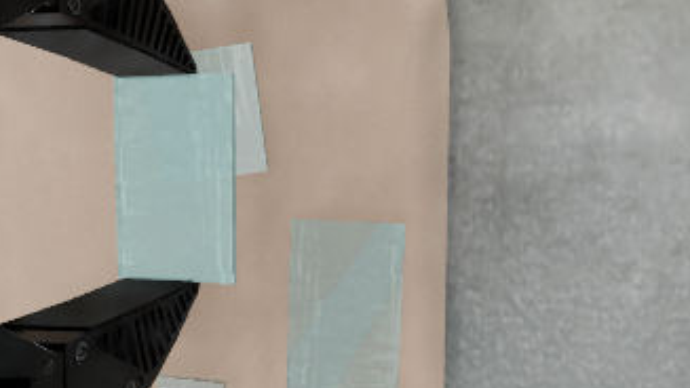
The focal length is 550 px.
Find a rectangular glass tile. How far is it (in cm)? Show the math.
Position in the image: (159, 146)
Edge pixels: (175, 75), (175, 280)
Span in the image = 280 - 75 = 205 px
Physical span ≈ 7.1 cm
Distance from the camera = focal length · physical span / span in the image = 550 · 7.1 / 205 = 19.0 cm
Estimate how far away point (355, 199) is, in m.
0.21
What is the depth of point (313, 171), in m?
0.21
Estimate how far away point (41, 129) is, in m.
0.23
